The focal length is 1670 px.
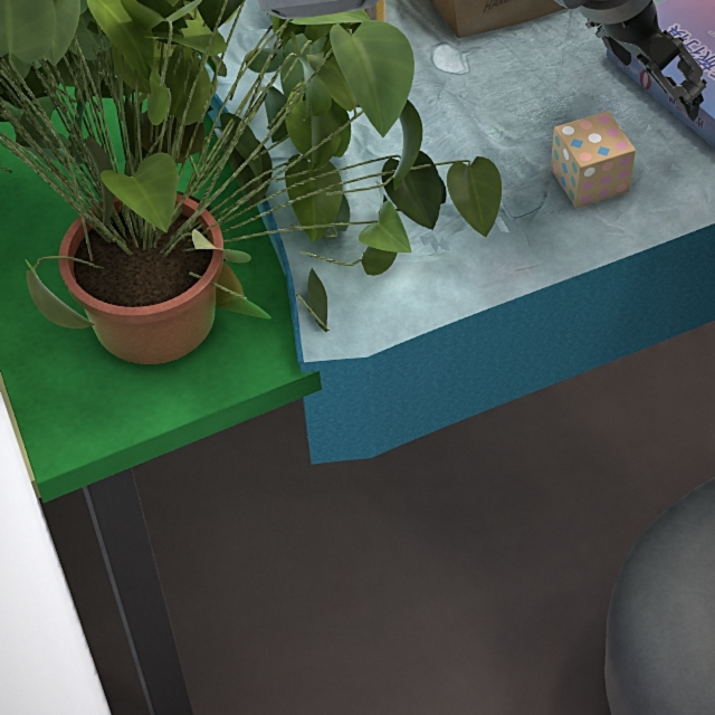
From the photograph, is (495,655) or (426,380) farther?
(495,655)

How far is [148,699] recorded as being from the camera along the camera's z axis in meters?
1.947

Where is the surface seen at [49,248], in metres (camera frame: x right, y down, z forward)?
(-0.285, -0.101, 1.549)

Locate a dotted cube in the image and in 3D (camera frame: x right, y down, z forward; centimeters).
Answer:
[607, 160], at (22.6, -17.9, 151.3)

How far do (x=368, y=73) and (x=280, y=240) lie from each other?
0.747ft

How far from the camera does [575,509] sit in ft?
7.310

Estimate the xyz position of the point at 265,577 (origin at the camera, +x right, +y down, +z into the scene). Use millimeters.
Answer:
(-120, 287, 2181)

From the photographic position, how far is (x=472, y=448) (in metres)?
2.293

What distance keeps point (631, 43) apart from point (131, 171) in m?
0.455

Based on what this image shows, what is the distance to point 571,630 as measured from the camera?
2120 mm

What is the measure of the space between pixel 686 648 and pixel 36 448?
2.548ft

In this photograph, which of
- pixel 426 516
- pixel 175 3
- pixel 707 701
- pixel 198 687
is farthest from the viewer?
pixel 426 516

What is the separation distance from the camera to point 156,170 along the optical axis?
1379 millimetres

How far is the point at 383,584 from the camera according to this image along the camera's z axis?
85.38 inches

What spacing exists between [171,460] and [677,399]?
70.9 cm

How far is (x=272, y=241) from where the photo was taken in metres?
1.540

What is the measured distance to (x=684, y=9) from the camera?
65.47 inches

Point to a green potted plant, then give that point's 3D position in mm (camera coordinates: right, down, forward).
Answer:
(145, 268), at (-180, -75, 1418)

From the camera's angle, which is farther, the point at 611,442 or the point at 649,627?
the point at 611,442
